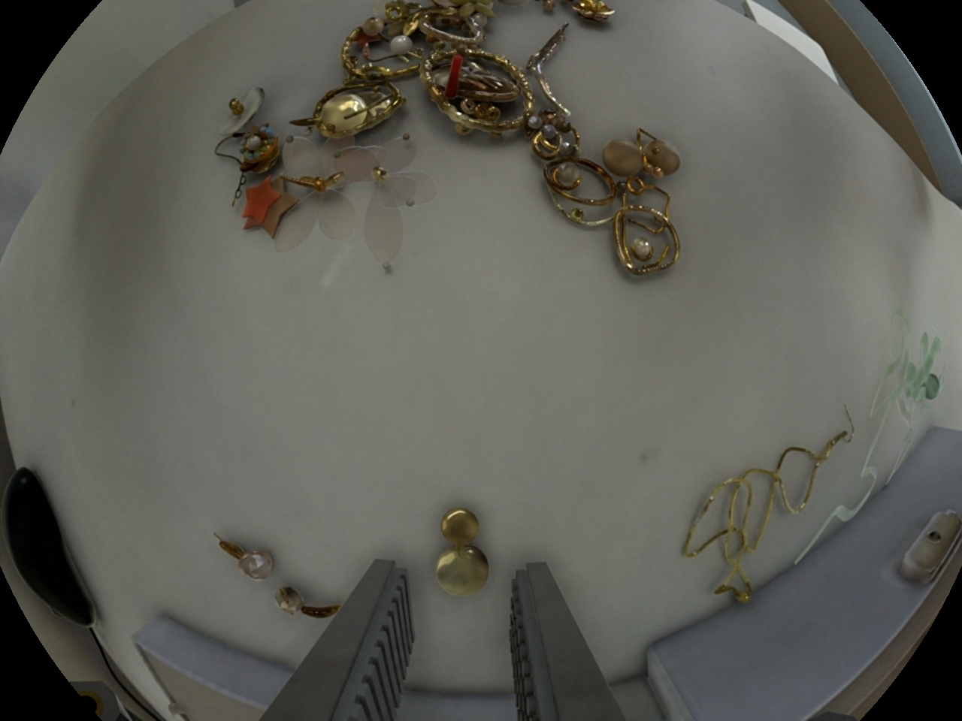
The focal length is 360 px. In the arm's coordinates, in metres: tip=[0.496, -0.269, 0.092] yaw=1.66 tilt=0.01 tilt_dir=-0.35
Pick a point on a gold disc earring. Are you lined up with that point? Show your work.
Gold disc earring: pixel (451, 570)
Going straight down, the gripper lands at: (463, 570)
Gap right in the image ≈ -0.004 m
Gap up in the image ≈ 0.000 m
Image right, in the arm's axes = (cos(yaw), sin(yaw)) = (cos(1.66), sin(1.66)) = (-0.089, 0.996)
Image up, in the arm's axes = (-sin(yaw), cos(yaw)) = (-0.996, -0.089)
Move = gap right × image right + gap up × image up = -0.004 × (-0.089, 0.996) + 0.000 × (-0.996, -0.089) = (0.000, -0.004) m
New position = tip + move = (0.496, -0.269) + (0.000, -0.004) = (0.496, -0.273) m
Length of the move = √(0.000² + (-0.004)²) = 0.004 m
Lined up (within 0.02 m)? 0.004 < 0.02, so yes
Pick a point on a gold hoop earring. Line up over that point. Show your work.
Gold hoop earring: pixel (573, 173)
Going straight down, the gripper lands at: (463, 570)
Gap right in the image ≈ 0.027 m
Gap up in the image ≈ 0.102 m
Image right, in the arm's axes = (cos(yaw), sin(yaw)) = (cos(1.66), sin(1.66)) = (-0.089, 0.996)
Image up, in the arm's axes = (-sin(yaw), cos(yaw)) = (-0.996, -0.089)
Move = gap right × image right + gap up × image up = 0.027 × (-0.089, 0.996) + 0.102 × (-0.996, -0.089) = (-0.104, 0.018) m
New position = tip + move = (0.496, -0.269) + (-0.104, 0.018) = (0.392, -0.251) m
Length of the move = √((-0.104)² + 0.018²) = 0.106 m
Lined up to begin with (within 0.02 m)? 0.106 ≥ 0.02, so no
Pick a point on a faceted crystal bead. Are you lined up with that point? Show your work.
Faceted crystal bead: pixel (294, 602)
Going straight down, the gripper lands at: (463, 570)
Gap right in the image ≈ -0.053 m
Gap up in the image ≈ -0.018 m
Image right, in the arm's axes = (cos(yaw), sin(yaw)) = (cos(1.66), sin(1.66)) = (-0.089, 0.996)
Image up, in the arm's axes = (-sin(yaw), cos(yaw)) = (-0.996, -0.089)
Move = gap right × image right + gap up × image up = -0.053 × (-0.089, 0.996) + (-0.018) × (-0.996, -0.089) = (0.023, -0.051) m
New position = tip + move = (0.496, -0.269) + (0.023, -0.051) = (0.519, -0.320) m
Length of the move = √(0.023² + (-0.051)²) = 0.056 m
Lined up (within 0.02 m)? 0.056 ≥ 0.02, so no
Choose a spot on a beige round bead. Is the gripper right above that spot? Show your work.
Beige round bead: pixel (621, 161)
Going straight down, the gripper lands at: (463, 570)
Gap right in the image ≈ 0.041 m
Gap up in the image ≈ 0.106 m
Image right, in the arm's axes = (cos(yaw), sin(yaw)) = (cos(1.66), sin(1.66)) = (-0.089, 0.996)
Image up, in the arm's axes = (-sin(yaw), cos(yaw)) = (-0.996, -0.089)
Move = gap right × image right + gap up × image up = 0.041 × (-0.089, 0.996) + 0.106 × (-0.996, -0.089) = (-0.109, 0.031) m
New position = tip + move = (0.496, -0.269) + (-0.109, 0.031) = (0.387, -0.238) m
Length of the move = √((-0.109)² + 0.031²) = 0.113 m
Lined up (within 0.02 m)? 0.113 ≥ 0.02, so no
